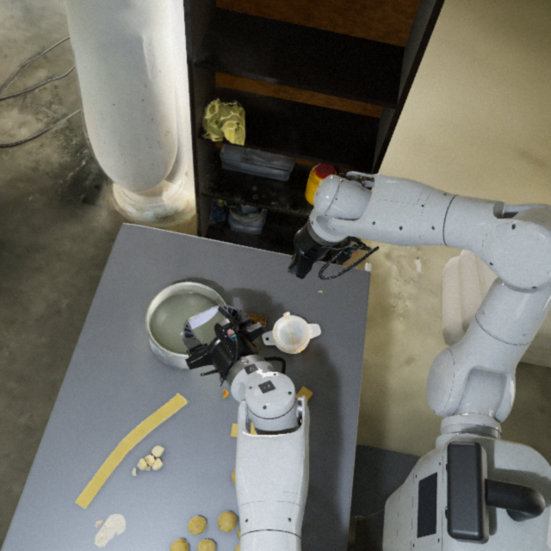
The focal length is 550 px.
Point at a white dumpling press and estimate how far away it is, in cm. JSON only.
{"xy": [285, 335], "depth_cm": 129.9}
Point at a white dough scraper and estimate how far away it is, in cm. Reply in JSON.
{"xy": [209, 314], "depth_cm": 109.0}
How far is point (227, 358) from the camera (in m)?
0.929
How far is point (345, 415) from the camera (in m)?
1.228
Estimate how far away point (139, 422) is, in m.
1.170
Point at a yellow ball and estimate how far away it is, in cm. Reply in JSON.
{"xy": [223, 522], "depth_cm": 106.4}
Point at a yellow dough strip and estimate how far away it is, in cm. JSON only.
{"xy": [162, 411], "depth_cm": 118.3}
